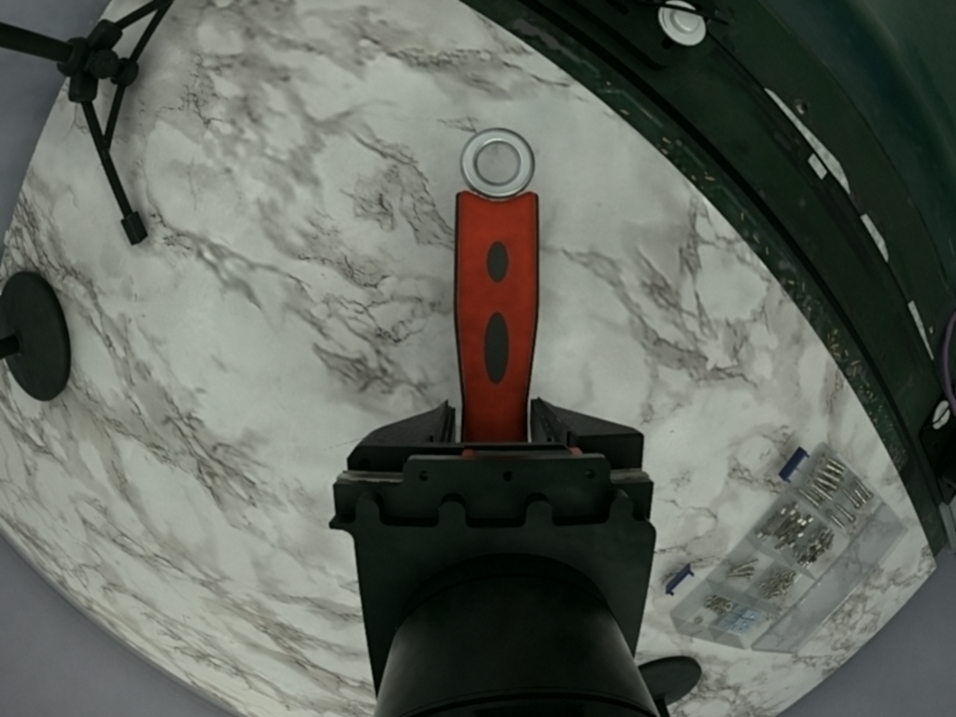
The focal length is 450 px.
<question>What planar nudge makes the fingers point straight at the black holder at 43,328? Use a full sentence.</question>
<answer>For the TCP to aim directly at the black holder at 43,328, the required in-plane correction is 336 millimetres left and 54 millimetres up.</answer>
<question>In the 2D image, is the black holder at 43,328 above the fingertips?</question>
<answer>Yes.</answer>
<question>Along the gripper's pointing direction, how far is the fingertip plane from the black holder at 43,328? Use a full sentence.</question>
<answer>Along the tool axis, the black holder at 43,328 sits beyond the tool tip by 27 millimetres.</answer>
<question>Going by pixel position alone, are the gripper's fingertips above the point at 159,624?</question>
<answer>Yes.</answer>
